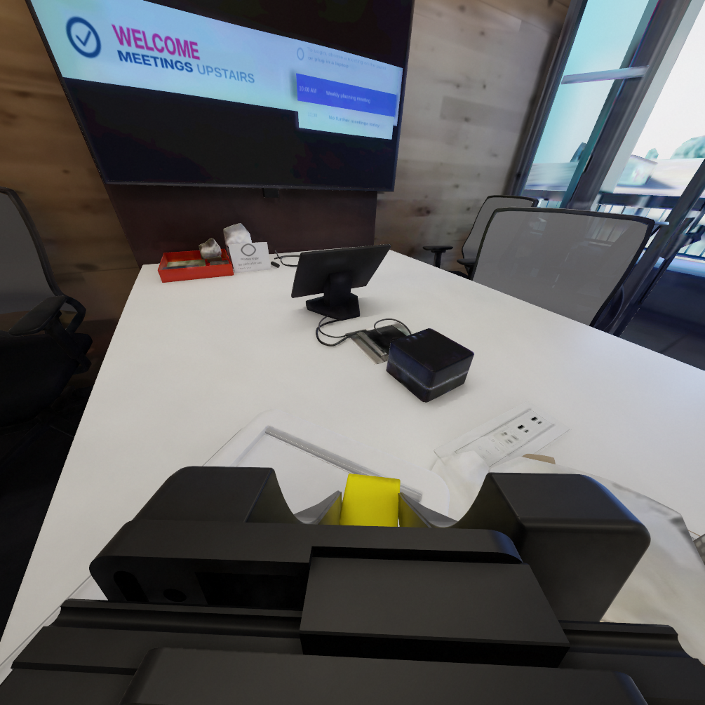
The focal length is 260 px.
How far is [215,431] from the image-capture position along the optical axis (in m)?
0.402

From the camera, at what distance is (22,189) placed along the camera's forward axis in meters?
1.058

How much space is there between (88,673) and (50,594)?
381 mm

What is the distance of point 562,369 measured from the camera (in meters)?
0.566

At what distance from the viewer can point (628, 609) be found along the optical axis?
0.622 ft

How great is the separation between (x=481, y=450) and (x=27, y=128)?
1.857 meters

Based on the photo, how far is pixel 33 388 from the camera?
911mm

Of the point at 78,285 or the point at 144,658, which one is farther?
the point at 78,285

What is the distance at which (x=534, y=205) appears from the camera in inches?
59.07

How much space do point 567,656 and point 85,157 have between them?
1786mm

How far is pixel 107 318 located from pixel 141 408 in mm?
1398

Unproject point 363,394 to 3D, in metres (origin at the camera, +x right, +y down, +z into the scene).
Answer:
(0.021, 0.079, 0.480)

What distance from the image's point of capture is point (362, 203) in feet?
4.771

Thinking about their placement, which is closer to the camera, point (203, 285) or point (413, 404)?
point (413, 404)

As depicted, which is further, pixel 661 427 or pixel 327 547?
pixel 661 427

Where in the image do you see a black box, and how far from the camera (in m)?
(413, 358), 0.463 m

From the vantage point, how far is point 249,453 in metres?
0.242

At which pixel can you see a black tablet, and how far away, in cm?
(311,278), 70.2 cm

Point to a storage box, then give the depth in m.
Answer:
(361, 471), 0.225 m

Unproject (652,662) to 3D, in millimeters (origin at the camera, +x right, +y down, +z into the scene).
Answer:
(34, 36, 29)

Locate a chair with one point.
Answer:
(34, 376)
